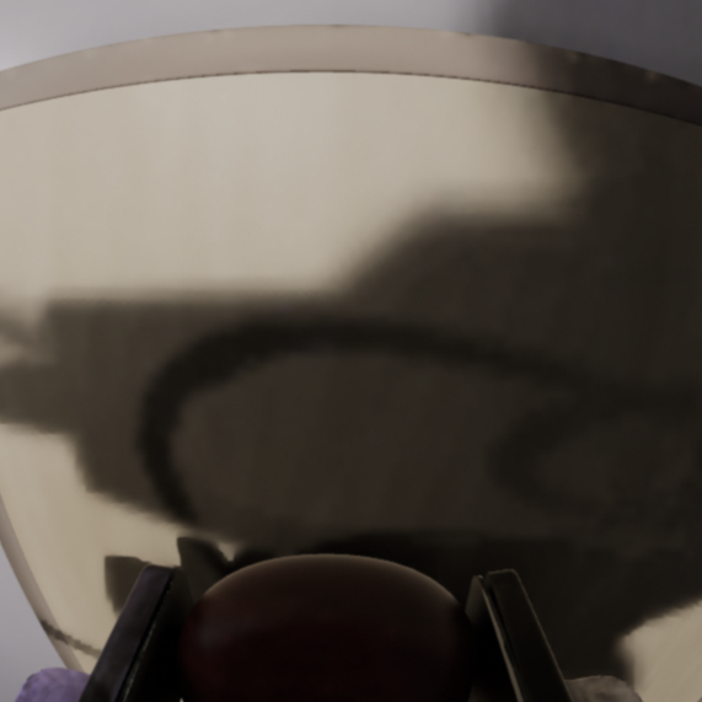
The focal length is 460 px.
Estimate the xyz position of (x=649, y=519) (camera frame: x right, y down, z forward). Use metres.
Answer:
(0.072, 0.042, 0.091)

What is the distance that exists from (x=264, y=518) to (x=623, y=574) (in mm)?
93

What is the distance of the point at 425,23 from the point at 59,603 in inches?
7.48

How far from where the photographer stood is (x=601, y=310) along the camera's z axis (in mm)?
74

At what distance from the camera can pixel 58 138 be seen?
0.062 metres

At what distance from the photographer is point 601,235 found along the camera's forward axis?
0.231 feet

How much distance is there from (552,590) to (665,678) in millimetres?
111

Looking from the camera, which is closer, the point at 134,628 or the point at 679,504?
the point at 134,628

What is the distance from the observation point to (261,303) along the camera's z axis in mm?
73

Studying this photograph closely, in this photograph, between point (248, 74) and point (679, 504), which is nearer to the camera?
point (248, 74)

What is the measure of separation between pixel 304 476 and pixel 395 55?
0.074 metres

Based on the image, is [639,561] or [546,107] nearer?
[546,107]

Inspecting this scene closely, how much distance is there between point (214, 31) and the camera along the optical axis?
58 millimetres

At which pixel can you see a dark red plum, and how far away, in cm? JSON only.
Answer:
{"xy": [343, 700], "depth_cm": 4.7}

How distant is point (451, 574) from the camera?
0.302ft

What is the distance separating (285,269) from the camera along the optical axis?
0.071 meters

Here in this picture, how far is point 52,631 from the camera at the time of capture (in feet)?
0.333

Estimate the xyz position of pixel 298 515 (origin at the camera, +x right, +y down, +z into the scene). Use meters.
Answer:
(-0.010, 0.032, 0.086)
